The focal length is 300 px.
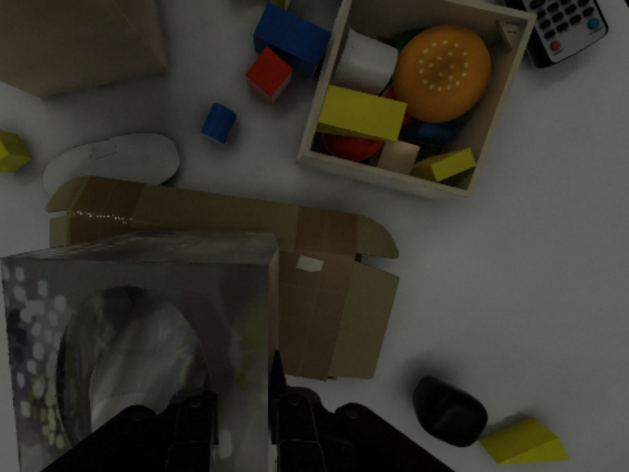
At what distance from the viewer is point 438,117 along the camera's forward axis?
272 millimetres

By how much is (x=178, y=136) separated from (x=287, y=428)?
0.895ft

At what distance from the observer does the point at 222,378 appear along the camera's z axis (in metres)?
0.111

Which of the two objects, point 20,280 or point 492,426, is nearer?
point 20,280

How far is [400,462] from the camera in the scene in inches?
3.65

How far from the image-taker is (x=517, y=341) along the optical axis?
0.360 meters

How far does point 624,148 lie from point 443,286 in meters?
0.196

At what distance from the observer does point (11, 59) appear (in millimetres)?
180

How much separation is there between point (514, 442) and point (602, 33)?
37.0 cm

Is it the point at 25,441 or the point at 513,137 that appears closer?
the point at 25,441

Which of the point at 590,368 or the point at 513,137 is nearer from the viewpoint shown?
the point at 513,137

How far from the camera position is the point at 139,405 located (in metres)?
0.094

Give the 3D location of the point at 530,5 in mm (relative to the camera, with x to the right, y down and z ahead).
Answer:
(161, -187, 296)

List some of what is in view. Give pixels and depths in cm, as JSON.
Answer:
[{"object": "yellow block", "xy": [517, 438], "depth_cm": 35.7}, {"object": "toy burger bun", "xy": [442, 56], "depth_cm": 25.7}]

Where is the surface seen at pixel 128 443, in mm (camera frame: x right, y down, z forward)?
(-58, 64, 81)

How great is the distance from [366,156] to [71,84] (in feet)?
0.926

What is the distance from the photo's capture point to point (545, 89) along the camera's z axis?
0.332m

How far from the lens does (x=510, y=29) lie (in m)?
0.261
